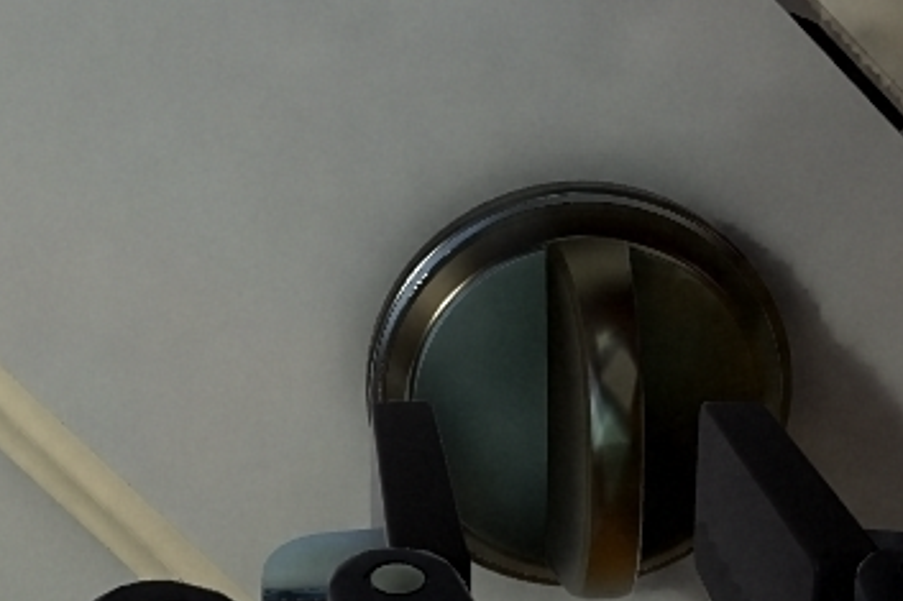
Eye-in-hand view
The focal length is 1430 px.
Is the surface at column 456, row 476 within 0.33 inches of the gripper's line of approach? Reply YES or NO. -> NO
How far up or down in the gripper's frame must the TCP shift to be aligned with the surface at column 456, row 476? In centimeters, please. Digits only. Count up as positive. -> -1.9
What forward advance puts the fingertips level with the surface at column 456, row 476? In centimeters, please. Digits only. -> 3.9
